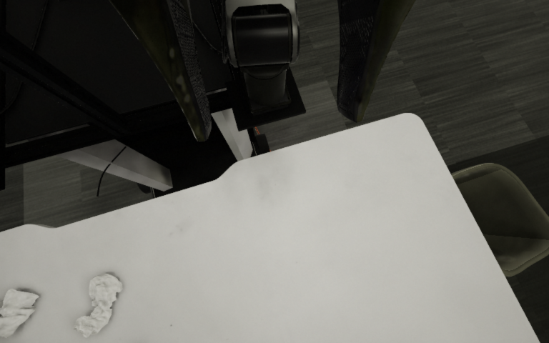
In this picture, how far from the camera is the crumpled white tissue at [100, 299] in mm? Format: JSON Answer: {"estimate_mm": 368}
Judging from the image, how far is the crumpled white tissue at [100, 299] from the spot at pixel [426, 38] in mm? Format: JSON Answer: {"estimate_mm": 1969}
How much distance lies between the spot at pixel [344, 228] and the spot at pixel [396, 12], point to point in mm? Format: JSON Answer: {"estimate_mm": 374}
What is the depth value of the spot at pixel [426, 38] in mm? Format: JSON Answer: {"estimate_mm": 1424}
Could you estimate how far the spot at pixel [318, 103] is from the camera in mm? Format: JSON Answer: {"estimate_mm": 1311}
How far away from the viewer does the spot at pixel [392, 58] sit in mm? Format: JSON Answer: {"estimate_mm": 1388}
